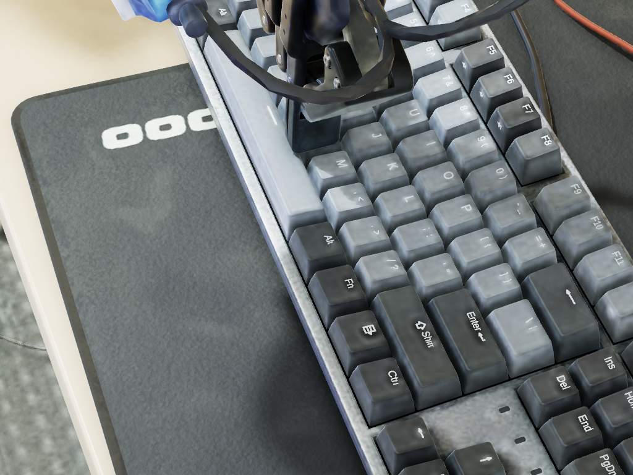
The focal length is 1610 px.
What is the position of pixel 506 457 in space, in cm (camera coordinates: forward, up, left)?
(59.0, -8.1, -7.0)

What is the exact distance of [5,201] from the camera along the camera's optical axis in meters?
0.699

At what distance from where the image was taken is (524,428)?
0.597 meters

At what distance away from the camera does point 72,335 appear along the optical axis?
65.4 centimetres

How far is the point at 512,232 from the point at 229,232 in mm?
122

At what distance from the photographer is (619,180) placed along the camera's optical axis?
2.314 feet

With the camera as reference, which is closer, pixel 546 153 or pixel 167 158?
pixel 546 153

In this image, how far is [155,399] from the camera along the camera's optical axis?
2.067 feet

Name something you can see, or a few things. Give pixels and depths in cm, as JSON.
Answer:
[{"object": "red mouse cable", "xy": [582, 20], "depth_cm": 76.4}, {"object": "black cable", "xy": [545, 110], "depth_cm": 72.3}]

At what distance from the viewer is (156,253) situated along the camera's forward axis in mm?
677

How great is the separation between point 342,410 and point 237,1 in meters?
0.217

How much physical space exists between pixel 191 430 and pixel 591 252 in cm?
17.2

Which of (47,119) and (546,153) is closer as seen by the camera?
(546,153)

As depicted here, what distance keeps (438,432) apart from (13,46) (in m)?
0.297

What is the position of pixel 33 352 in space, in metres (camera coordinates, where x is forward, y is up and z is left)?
(1.597, -0.114, 0.280)

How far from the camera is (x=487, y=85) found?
27.20 inches

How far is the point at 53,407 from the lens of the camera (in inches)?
61.26

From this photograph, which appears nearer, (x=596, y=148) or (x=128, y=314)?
(x=128, y=314)
